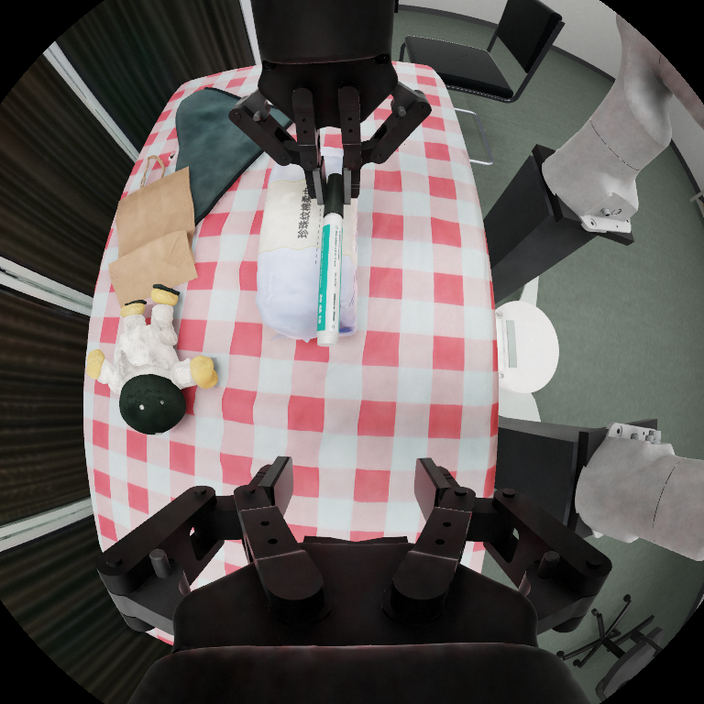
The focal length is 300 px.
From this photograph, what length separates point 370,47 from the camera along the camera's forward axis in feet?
0.293

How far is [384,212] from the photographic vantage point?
0.369 m

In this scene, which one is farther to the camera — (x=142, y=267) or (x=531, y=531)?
(x=142, y=267)

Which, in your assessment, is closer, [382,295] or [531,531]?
[531,531]

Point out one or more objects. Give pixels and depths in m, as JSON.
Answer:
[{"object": "marker pen", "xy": [325, 311], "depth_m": 0.200}, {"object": "plush doll", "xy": [147, 401], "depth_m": 0.264}, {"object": "brown paper bag", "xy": [157, 206], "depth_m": 0.358}]

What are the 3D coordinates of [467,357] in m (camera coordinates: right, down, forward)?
(0.140, 0.006, 0.342)

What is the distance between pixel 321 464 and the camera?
1.063 feet

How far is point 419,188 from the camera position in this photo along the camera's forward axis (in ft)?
1.223

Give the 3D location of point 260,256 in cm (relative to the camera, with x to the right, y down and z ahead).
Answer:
(-8.2, -8.6, 24.8)

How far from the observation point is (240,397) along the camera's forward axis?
33.5 centimetres

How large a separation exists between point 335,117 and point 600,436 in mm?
483

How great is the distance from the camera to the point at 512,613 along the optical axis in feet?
0.129

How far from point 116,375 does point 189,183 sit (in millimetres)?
305

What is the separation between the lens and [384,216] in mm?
367

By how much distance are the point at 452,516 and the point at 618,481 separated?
366mm

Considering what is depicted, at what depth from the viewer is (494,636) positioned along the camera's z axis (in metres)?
0.034

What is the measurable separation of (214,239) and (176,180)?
0.149 metres

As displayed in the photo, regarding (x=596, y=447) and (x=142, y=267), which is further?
(x=142, y=267)
